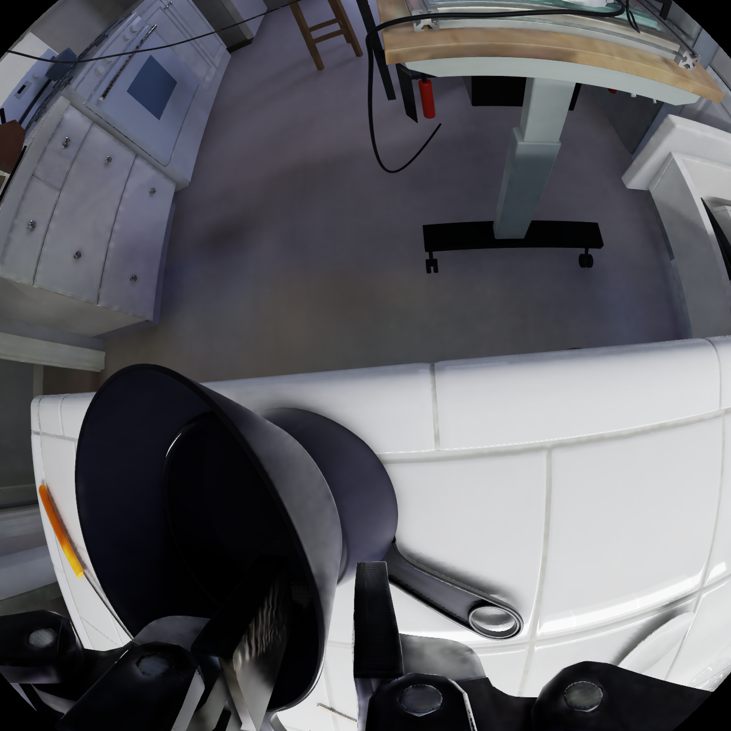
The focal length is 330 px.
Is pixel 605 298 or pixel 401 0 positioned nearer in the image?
pixel 401 0

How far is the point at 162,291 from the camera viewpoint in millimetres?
1394

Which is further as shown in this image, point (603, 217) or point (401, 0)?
point (603, 217)

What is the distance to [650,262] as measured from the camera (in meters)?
0.884

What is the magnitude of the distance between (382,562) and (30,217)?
137.7 centimetres

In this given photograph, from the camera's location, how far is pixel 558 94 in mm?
362

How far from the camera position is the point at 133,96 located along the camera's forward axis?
2.875 feet

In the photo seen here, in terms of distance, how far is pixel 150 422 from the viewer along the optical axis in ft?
0.292

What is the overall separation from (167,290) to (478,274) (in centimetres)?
139.7

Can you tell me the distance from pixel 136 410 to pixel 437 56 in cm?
52.3

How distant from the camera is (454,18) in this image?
26.7 cm

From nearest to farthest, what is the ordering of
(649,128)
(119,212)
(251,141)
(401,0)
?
(401,0)
(649,128)
(119,212)
(251,141)

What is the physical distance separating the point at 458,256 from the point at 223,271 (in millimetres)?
972

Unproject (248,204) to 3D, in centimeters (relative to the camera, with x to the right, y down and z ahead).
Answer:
(-53.5, -73.7, 132.0)

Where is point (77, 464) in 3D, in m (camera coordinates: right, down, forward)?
(-0.089, 0.030, 0.071)

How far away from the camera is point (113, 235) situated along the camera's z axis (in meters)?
1.011

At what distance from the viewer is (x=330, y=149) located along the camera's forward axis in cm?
125.4

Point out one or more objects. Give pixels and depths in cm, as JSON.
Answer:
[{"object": "orange-handled utensil", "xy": [49, 506], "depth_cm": 19.6}]
